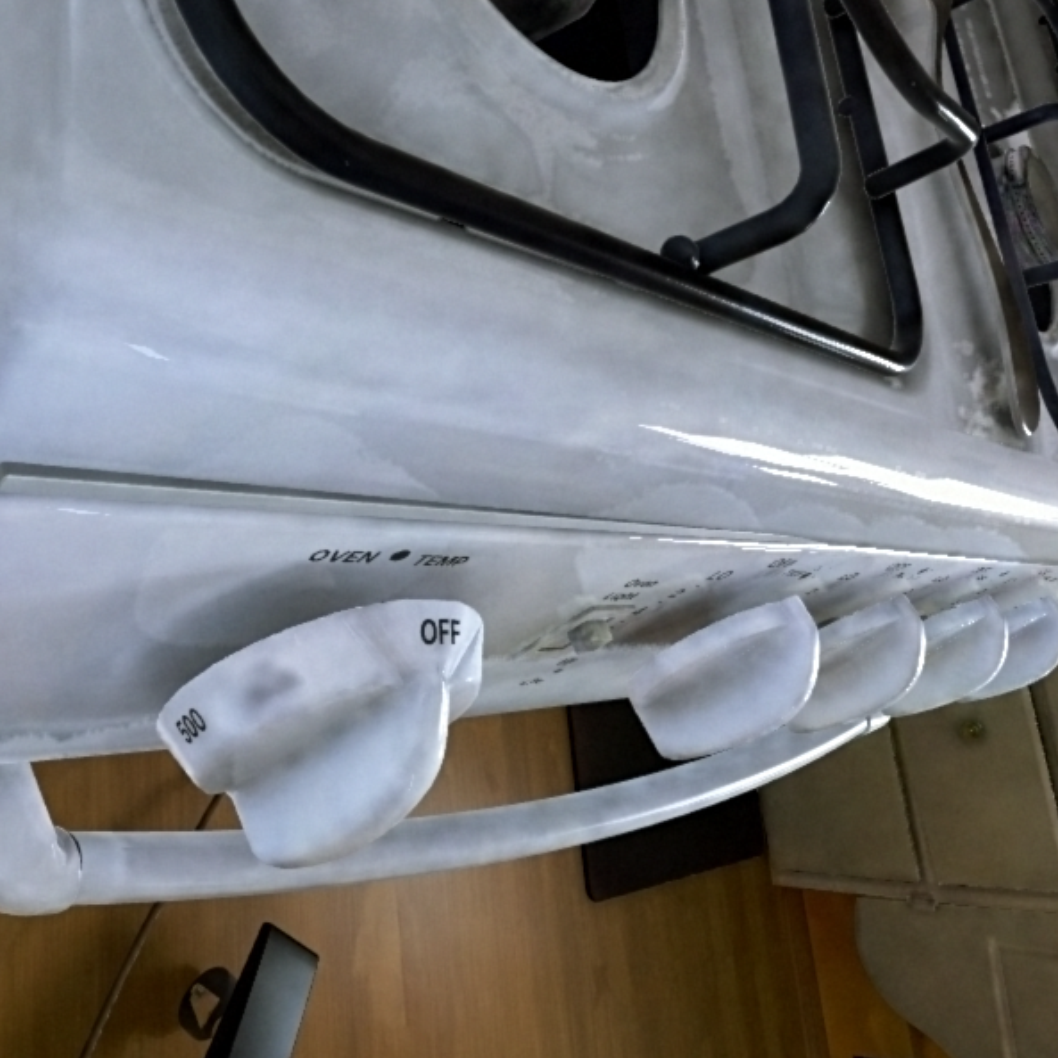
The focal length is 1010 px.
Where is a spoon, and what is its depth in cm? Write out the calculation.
Location: (1010, 339)
Edge pixels: (964, 164), (1034, 433)
Size in the image = √((1034 - 964)² + (433 - 164)²) = 278 px
Physical size ≈ 8.5 cm
Depth = focal length · physical size / size in the image = 1010 · 8.5 / 278 = 30.9 cm
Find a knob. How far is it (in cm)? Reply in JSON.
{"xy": [298, 710], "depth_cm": 15.7}
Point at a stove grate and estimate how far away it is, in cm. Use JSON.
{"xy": [363, 163], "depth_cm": 13.3}
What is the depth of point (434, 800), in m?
1.327
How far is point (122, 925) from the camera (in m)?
1.016
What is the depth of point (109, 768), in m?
1.045
